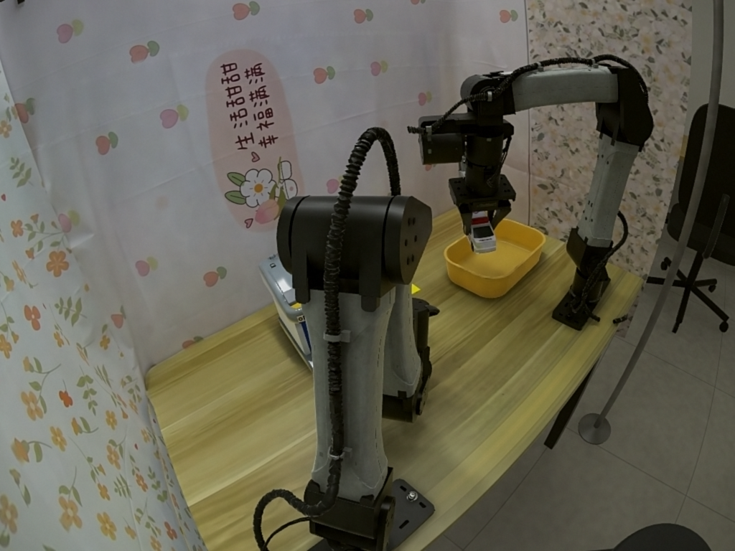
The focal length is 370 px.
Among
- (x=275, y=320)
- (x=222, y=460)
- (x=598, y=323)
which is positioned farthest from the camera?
(x=275, y=320)

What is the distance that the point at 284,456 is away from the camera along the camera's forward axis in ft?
1.603

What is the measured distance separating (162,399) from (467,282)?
25.49 inches

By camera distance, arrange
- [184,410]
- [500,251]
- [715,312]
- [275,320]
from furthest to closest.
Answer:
[715,312] > [500,251] > [275,320] > [184,410]

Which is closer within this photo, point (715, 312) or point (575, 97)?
point (575, 97)

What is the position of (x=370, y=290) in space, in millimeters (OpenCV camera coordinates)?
(2, 10, 239)

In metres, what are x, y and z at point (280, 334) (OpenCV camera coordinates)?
(-0.174, 0.118, 0.711)

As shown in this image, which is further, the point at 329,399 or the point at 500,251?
the point at 500,251

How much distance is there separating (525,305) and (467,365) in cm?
19.9

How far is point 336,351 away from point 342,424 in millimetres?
63

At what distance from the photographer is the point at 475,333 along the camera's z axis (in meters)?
0.647

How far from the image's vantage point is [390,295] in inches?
10.53

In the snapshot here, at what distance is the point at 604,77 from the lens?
40.4 centimetres

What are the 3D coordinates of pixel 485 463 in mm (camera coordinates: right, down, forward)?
(162, 259, 440)

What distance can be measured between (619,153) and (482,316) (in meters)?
0.391

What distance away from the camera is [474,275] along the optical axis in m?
0.699

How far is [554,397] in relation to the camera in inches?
19.87

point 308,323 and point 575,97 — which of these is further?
point 575,97

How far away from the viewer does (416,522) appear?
379 millimetres

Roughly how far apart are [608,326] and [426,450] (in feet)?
1.416

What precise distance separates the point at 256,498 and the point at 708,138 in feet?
3.485

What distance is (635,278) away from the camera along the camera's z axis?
27.37 inches

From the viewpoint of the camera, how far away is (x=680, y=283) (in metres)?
1.490
